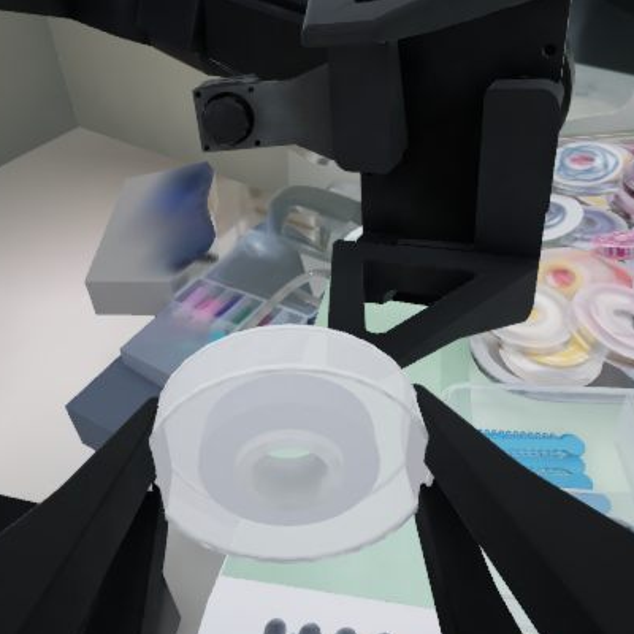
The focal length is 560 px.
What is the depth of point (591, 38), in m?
0.707
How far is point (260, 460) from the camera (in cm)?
10.5
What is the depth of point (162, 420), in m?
0.089
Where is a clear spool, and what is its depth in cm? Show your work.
Position in the image: (219, 419)
Endpoints: (155, 465), (423, 422)
Apparent size = √((423 - 155)² + (465 - 422)²) = 271 px
True size ≈ 4.5 cm
Distance from the camera = focal length × true size / apparent size = 560 × 4.5 / 271 = 9.3 cm
